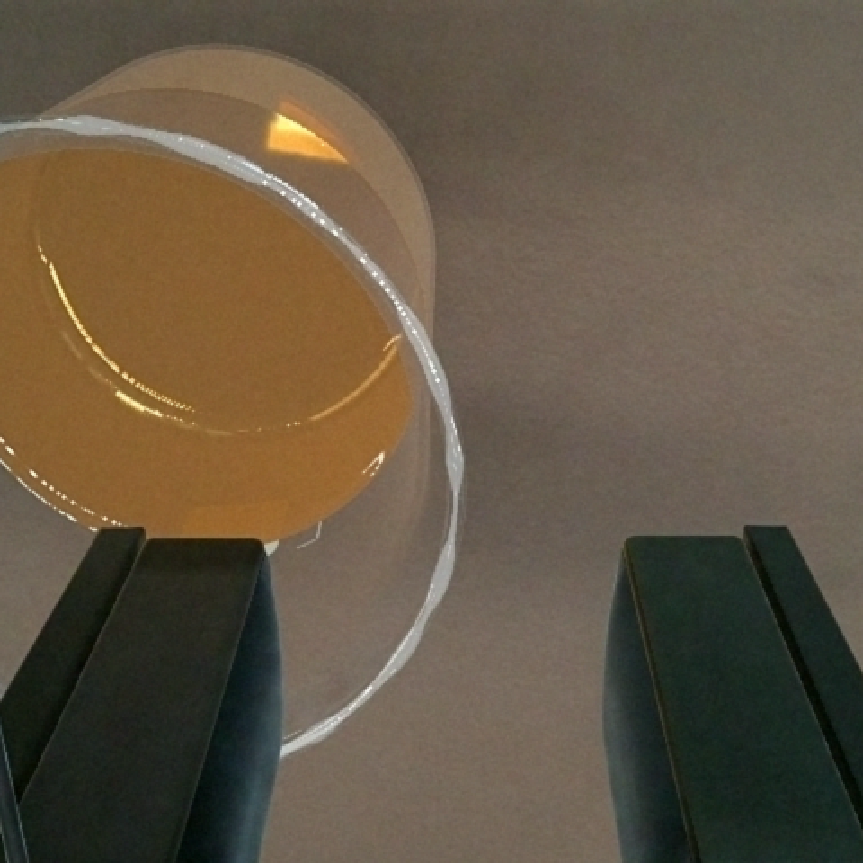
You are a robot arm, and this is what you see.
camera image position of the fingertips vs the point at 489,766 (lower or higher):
higher
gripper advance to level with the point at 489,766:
5 inches
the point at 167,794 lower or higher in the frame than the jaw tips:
lower
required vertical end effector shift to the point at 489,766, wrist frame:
down 4 inches
